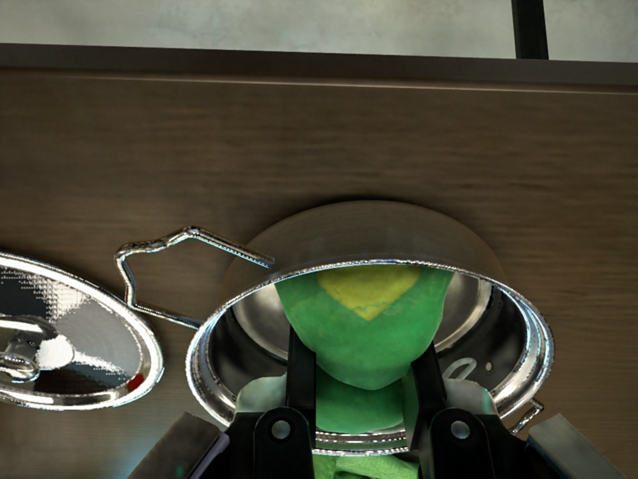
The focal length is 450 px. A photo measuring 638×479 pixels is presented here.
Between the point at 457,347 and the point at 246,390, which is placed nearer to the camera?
the point at 246,390

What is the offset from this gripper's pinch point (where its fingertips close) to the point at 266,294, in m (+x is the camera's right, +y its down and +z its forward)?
(-0.028, -0.006, 0.004)

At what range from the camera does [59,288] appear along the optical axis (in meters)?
0.143

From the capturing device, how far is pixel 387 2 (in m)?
0.736

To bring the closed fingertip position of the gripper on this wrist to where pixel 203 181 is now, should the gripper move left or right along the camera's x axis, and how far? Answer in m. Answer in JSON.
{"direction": "left", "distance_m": 0.041}

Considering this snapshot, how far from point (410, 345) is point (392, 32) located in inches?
30.19

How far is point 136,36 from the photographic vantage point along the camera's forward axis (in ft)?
2.525

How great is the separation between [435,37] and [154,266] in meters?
0.771

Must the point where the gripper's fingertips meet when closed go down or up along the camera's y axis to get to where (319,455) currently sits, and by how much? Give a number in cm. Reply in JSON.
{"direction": "down", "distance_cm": 6.9}

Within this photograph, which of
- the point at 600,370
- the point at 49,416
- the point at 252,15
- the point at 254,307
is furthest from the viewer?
the point at 252,15

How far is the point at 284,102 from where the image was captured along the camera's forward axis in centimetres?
10.1

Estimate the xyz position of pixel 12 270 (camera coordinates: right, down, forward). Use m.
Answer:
(-0.094, 0.009, 0.137)

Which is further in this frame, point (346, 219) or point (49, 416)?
point (49, 416)

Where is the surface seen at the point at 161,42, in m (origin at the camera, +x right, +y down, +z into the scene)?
(-0.273, -0.340, 0.777)

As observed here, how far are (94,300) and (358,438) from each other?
10.3 cm

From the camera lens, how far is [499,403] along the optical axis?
0.142 metres

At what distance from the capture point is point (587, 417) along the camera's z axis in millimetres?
208

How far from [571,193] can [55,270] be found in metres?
0.148

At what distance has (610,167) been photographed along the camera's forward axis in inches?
4.47

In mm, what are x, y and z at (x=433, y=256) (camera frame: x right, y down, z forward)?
(26, 4, 102)

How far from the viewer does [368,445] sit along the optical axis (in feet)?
0.526

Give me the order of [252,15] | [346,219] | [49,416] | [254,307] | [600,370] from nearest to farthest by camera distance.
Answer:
1. [346,219]
2. [254,307]
3. [600,370]
4. [49,416]
5. [252,15]

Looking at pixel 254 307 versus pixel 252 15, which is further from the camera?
pixel 252 15

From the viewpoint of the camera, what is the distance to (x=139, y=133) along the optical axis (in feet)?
0.349

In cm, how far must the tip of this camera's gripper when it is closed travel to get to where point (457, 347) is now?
4.7

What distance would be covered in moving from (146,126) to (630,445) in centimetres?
27.0

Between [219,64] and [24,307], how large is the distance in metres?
0.108
